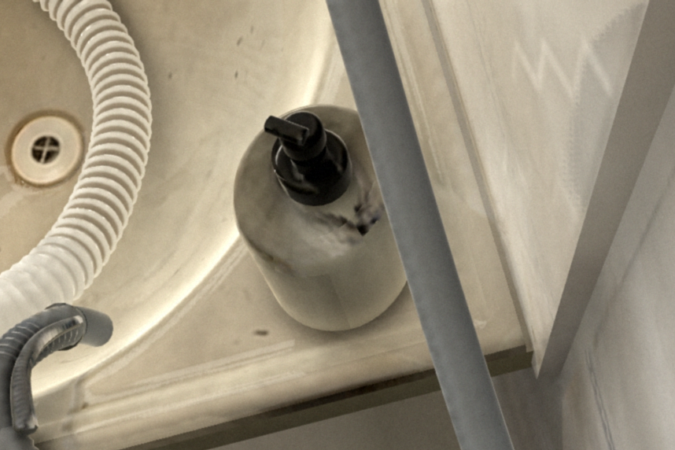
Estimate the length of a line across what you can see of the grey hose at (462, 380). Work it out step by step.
Real size ≈ 1.5 cm
Opposite edges: (441, 387), (489, 372)
Apparent size = √((489 - 441)² + (387 - 372)²) = 50 px
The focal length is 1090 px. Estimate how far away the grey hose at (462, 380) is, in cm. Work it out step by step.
Depth = focal length × real size / apparent size = 1090 × 1.5 / 50 = 32.7 cm
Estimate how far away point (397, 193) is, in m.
0.315
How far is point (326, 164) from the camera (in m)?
0.413
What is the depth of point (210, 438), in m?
0.530
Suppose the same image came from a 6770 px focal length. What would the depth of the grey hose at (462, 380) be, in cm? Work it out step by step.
Depth = focal length × real size / apparent size = 6770 × 1.5 / 50 = 203.1 cm
